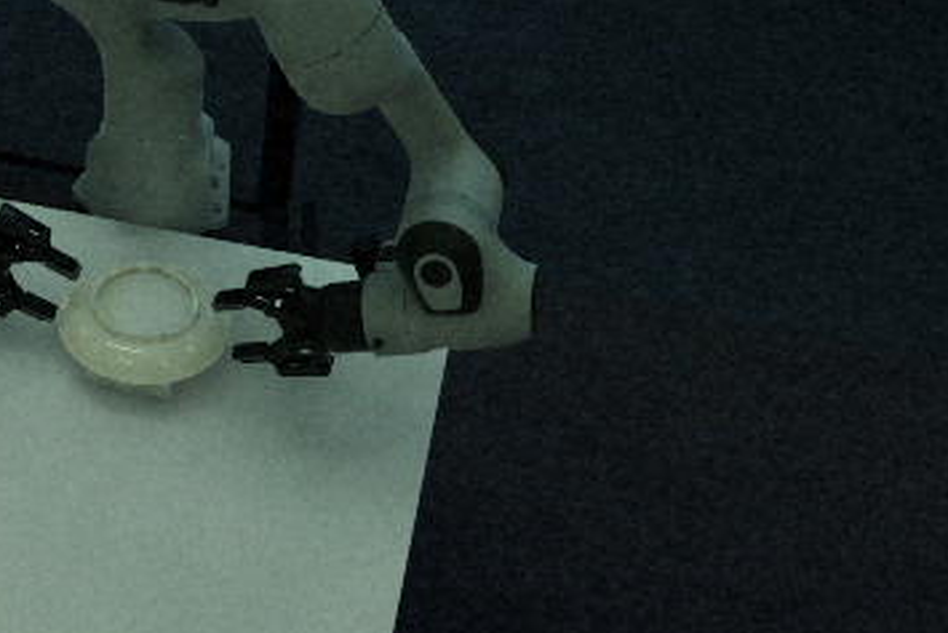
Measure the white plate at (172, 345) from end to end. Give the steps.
Physical size ≈ 18.0 cm
Endpoints: (59, 323), (229, 323)
Apparent size = 229 − 59 = 170 px
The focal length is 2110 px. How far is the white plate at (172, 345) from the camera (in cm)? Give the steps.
Distance = focal length × physical size / apparent size = 2110 × 18.0 / 170 = 223.4 cm
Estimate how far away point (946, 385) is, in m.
3.547
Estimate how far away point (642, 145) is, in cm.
390.2
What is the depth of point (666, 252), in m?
3.704
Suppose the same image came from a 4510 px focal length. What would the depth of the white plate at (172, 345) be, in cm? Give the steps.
Distance = focal length × physical size / apparent size = 4510 × 18.0 / 170 = 477.5 cm
